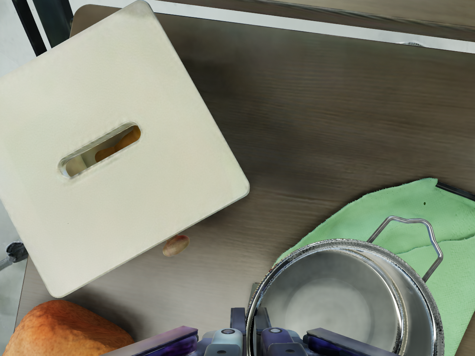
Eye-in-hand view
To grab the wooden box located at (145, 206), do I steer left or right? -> left
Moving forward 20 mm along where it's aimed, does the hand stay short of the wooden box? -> yes
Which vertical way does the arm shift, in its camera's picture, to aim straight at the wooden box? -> up
